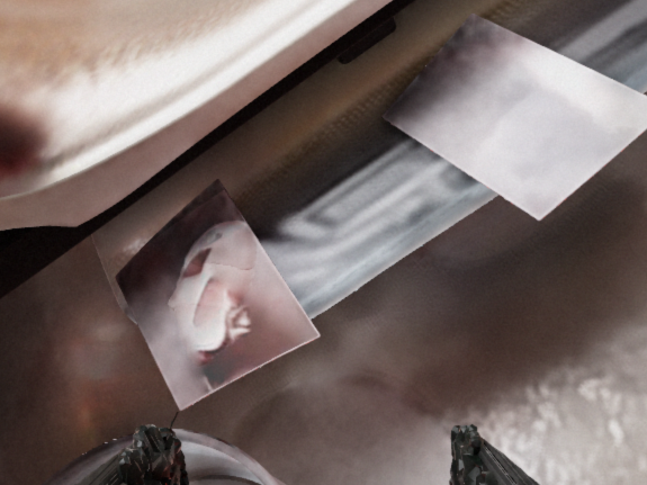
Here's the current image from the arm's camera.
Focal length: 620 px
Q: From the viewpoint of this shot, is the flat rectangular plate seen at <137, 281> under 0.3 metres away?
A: no
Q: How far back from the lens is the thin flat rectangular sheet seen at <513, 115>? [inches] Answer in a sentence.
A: From the viewpoint of this photo, the thin flat rectangular sheet seen at <513, 115> is 15.2 inches away.
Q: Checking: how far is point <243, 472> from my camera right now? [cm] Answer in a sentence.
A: Along the camera's viewing axis, point <243, 472> is 57.0 centimetres out.
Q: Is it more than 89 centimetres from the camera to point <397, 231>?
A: no
